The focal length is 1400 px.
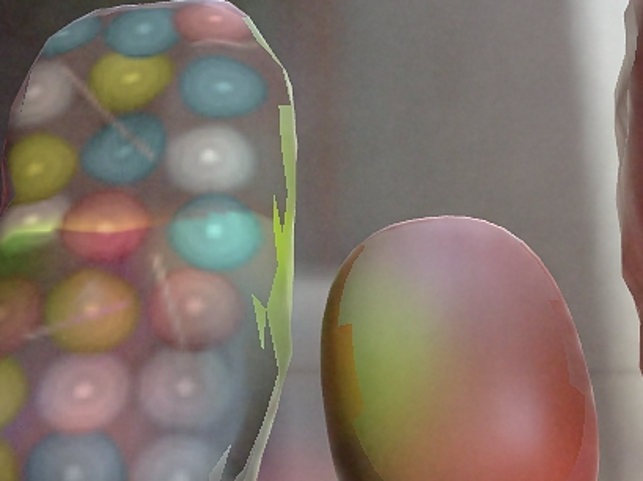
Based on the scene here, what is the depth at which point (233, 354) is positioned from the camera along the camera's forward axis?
209 mm

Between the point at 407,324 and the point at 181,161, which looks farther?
the point at 181,161

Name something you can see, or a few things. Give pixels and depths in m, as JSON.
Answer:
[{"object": "lumpy wrapped package", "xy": [164, 206], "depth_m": 0.225}]

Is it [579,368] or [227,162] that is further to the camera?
[227,162]

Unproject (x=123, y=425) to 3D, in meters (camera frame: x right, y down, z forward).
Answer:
(-0.029, 0.027, 0.201)

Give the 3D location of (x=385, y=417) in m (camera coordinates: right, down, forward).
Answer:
(0.009, 0.025, 0.195)

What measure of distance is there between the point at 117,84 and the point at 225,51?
2.0 cm

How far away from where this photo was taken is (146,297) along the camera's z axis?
21.3 centimetres

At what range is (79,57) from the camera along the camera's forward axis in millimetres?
245

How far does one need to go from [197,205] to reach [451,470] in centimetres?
6.2

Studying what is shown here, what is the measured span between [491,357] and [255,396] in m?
0.036

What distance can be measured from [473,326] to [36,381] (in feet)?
0.214

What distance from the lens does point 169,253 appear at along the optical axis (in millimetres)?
217

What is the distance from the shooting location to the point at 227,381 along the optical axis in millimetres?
207

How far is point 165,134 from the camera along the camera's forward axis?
9.11 inches

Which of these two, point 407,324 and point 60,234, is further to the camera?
point 60,234

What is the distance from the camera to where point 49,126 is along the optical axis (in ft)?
0.779

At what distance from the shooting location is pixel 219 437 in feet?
0.664
